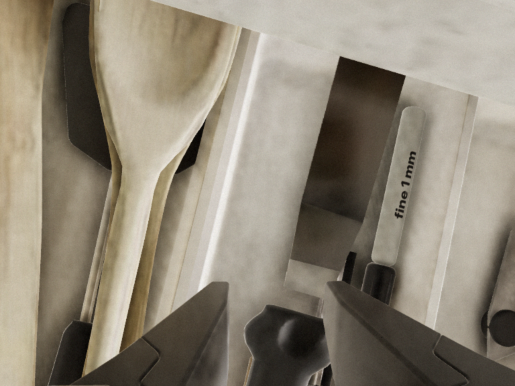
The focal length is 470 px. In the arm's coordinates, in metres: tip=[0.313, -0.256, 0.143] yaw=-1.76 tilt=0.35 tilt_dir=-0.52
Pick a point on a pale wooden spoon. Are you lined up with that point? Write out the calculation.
Pale wooden spoon: pixel (137, 88)
Going straight down, the gripper lands at: (230, 261)
Offset right in the picture ~ -0.037 m
Offset up in the picture ~ 0.065 m
Picture right, in the arm's axes = (cos(yaw), sin(yaw)) = (cos(-1.76), sin(-1.76)) = (-0.188, -0.982)
Picture up, in the arm's axes = (-sin(yaw), cos(yaw)) = (0.982, -0.188)
Move = offset right * picture right + offset up * picture up = -0.037 * (-0.188, -0.982) + 0.065 * (0.982, -0.188) = (0.071, 0.024) m
Goal = tip + move = (0.313, -0.256) + (0.071, 0.024) = (0.384, -0.232) m
Length of the move = sqrt(0.071**2 + 0.024**2) = 0.075 m
Lined up (within 0.02 m)? 0.075 >= 0.02, so no
